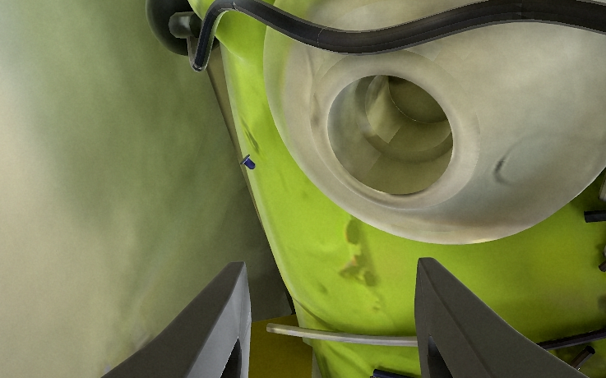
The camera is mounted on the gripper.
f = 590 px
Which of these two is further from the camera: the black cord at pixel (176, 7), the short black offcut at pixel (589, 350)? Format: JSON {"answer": "black cord"}
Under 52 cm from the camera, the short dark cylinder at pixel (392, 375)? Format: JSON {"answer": true}
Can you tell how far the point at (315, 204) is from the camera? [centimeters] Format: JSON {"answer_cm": 23.9}
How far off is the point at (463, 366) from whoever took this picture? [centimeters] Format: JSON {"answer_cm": 8.0}
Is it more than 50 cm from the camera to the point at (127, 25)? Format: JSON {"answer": false}
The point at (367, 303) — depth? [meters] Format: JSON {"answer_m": 0.255}
